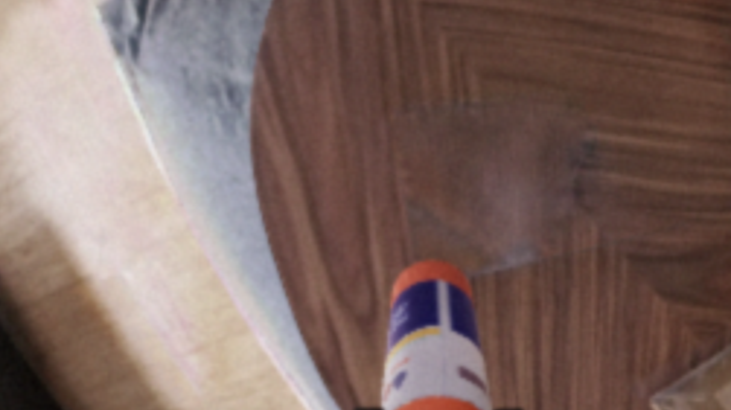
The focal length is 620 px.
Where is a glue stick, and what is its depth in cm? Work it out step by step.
Pixel: (441, 298)
Edge pixels: (387, 338), (480, 340)
Span in pixels = √((480 - 387)² + (340 - 338)²) = 93 px
Real span ≈ 2.5 cm
Distance from the camera = focal length · real span / span in pixels = 620 · 2.5 / 93 = 16.7 cm
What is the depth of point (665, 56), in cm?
26.6
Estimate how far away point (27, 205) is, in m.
1.371
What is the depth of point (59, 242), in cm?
140.6
